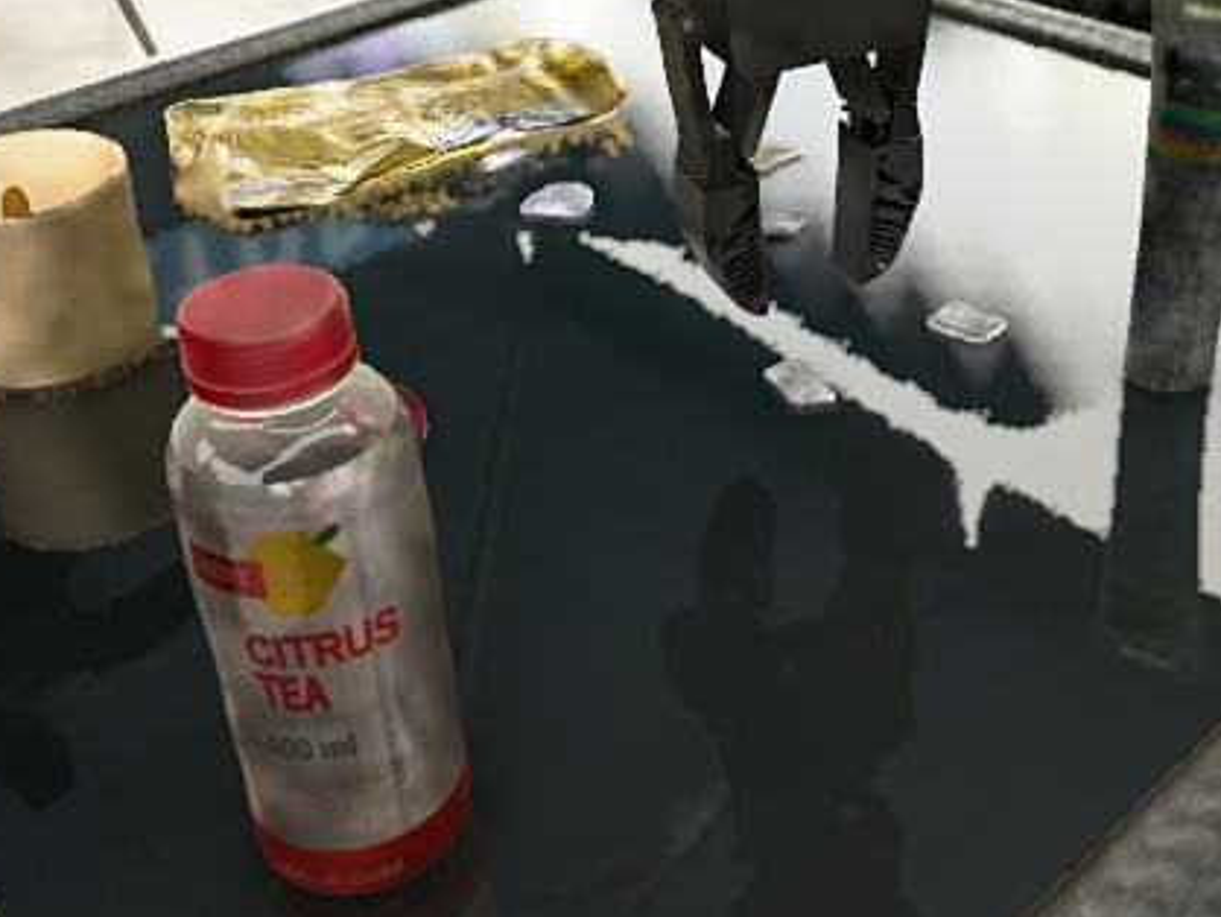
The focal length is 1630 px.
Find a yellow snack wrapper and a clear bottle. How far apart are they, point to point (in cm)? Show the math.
Yellow snack wrapper: at (290, 127), depth ≈ 84.3 cm
Clear bottle: at (369, 789), depth ≈ 42.4 cm
Gap across the image ≈ 26.8 cm
Depth gap = 84.3 - 42.4 = 41.9 cm
Total distance = √(gap across the image² + depth gap²) = √(26.8² + 41.9²) = 49.7 cm
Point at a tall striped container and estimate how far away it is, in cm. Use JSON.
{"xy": [1187, 273], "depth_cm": 61.8}
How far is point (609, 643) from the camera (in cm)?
53.2
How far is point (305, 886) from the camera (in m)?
0.443
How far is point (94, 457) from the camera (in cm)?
63.2
